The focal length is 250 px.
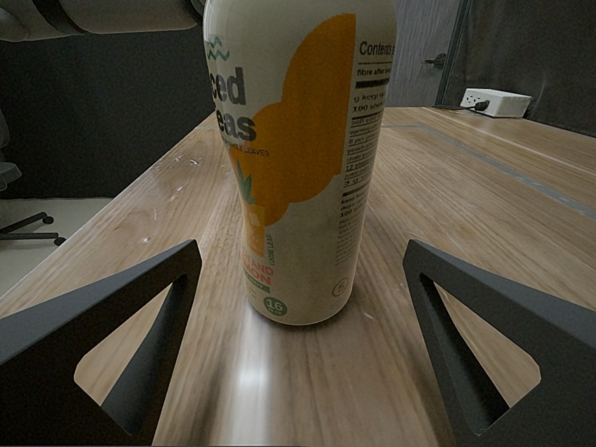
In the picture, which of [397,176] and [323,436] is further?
[397,176]

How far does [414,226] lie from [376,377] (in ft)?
0.456

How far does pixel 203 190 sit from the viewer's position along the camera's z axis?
0.276 meters

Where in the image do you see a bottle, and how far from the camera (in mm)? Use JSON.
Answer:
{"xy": [294, 116], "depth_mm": 74}

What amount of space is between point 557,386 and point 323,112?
0.080 m

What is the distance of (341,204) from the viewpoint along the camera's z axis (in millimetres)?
95

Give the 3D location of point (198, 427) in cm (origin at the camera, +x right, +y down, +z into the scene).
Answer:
(-4.0, 8.2, 10.2)

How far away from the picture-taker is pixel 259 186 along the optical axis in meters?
0.089

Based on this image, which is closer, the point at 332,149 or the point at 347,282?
the point at 332,149

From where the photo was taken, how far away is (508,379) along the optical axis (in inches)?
4.61

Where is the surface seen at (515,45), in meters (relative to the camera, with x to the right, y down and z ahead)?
(0.501, -0.410, 0.579)

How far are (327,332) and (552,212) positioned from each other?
259mm

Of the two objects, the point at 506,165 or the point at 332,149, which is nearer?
the point at 332,149

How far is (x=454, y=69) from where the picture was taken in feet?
2.569

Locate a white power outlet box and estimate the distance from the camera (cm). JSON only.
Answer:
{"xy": [502, 102], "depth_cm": 56.1}

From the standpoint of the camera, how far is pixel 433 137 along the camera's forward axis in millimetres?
450

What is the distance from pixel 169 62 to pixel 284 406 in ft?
6.448

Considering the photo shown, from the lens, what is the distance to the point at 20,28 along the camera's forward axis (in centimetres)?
25.3

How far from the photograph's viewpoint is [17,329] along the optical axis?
0.153 ft
